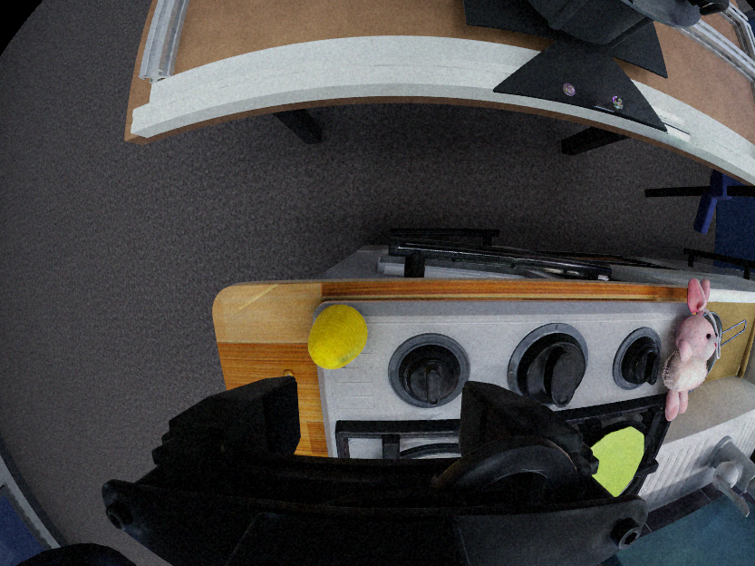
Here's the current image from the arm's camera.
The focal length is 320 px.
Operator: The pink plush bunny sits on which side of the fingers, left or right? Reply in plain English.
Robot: Right, as far as I can tell.
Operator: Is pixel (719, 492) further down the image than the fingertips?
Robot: Yes.
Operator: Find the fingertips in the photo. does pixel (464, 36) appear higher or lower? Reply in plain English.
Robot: In the photo, pixel (464, 36) appears higher than the fingertips.
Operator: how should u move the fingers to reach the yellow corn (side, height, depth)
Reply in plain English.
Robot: 2.3 centimeters to the left, 1.9 centimeters up and 4.5 centimeters forward in the hand's frame.
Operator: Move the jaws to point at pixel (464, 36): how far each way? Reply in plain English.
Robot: 5.1 centimeters to the right and 20.9 centimeters up in the gripper frame.
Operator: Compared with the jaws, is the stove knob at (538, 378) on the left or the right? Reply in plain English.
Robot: Right, no doubt.
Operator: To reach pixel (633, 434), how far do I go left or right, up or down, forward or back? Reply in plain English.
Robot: Looks like 17.7 centimeters to the right, 5.6 centimeters down and 7.0 centimeters forward.
